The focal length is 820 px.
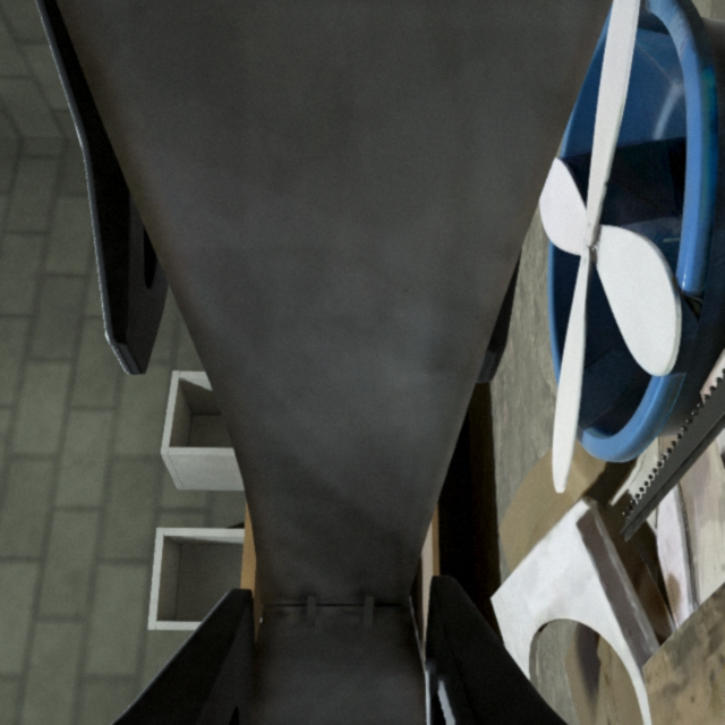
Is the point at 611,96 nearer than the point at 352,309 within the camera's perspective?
No

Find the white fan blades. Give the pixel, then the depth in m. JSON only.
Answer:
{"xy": [634, 297], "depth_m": 0.494}

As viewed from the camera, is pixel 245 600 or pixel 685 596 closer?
pixel 245 600

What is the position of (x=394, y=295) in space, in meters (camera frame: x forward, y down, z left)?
(0.089, -0.007, -0.004)

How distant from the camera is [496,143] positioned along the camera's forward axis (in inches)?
3.21

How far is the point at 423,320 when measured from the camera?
0.296 feet

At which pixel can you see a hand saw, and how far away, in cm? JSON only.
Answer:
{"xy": [713, 419], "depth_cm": 26.4}

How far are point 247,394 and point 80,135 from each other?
0.07m

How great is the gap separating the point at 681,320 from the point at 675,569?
78.9 cm

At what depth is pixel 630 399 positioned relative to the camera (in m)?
0.65

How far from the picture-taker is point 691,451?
0.28 metres

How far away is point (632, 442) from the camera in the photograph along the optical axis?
19.77 inches

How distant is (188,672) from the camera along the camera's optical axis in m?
0.09

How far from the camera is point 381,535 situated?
0.10 metres

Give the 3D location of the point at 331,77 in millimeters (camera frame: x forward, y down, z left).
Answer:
(79, -27, 3)

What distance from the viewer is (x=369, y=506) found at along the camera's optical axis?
10.2 cm

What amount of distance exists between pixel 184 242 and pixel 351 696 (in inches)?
2.73

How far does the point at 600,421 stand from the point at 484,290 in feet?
1.82

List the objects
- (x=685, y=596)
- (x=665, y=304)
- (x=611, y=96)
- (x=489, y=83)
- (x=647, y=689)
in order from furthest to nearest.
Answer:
(x=685, y=596), (x=611, y=96), (x=665, y=304), (x=647, y=689), (x=489, y=83)
